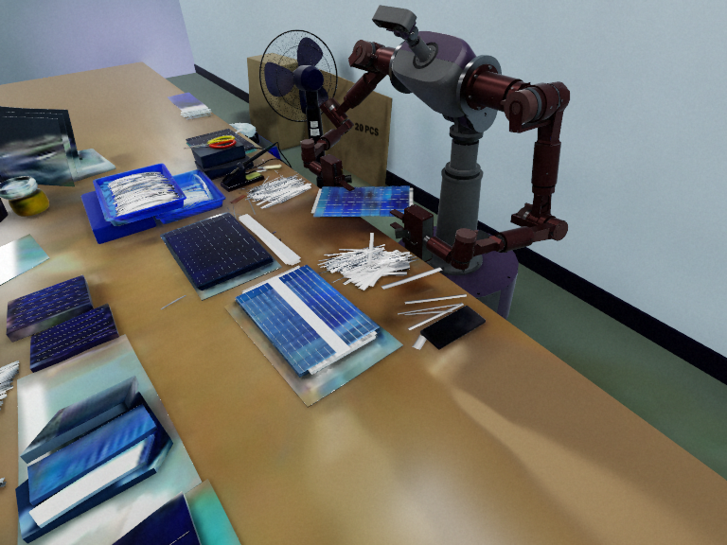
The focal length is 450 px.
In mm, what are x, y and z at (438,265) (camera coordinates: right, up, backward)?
(326, 31, -1942)

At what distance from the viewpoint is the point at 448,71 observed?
4.293ft

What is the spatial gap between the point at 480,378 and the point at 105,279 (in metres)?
1.033

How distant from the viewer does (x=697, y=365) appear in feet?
6.044

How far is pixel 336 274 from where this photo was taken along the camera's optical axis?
1227 millimetres

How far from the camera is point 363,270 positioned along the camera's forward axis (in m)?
1.228

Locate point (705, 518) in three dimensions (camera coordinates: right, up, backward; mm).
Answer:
(533, -383, -700)

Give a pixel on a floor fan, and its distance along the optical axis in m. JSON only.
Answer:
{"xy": [274, 80], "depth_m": 2.108}

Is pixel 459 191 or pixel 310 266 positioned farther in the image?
pixel 459 191

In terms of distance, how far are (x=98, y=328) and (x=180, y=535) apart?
581mm

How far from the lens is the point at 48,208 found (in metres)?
1.598

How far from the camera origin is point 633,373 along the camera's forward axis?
72.36 inches

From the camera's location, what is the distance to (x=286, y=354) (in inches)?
38.27

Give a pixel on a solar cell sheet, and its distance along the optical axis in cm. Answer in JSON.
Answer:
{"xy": [398, 197], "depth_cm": 154.9}

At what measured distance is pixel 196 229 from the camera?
1.392 metres

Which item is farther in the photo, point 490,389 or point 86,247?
point 86,247

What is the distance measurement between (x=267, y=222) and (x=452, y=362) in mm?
791

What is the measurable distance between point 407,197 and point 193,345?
0.859 meters

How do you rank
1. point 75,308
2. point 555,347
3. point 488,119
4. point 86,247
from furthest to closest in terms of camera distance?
point 555,347
point 488,119
point 86,247
point 75,308
